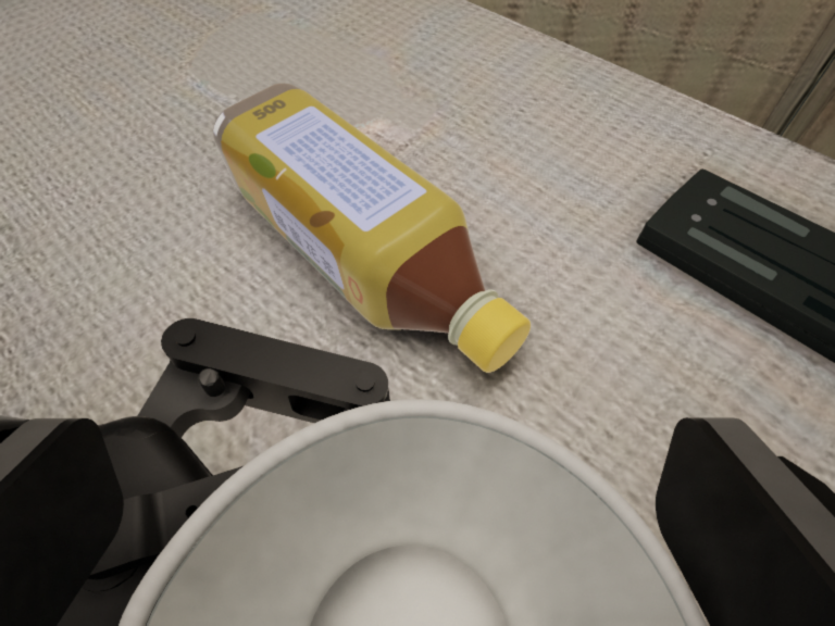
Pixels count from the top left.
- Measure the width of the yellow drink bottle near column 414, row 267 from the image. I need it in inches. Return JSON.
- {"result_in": 2.9}
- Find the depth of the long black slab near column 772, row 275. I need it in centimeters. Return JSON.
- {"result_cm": 24.3}
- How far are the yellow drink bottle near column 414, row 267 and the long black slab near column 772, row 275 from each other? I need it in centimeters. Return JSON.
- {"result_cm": 17.8}
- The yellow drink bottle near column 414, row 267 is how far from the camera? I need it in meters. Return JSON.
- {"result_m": 0.216}
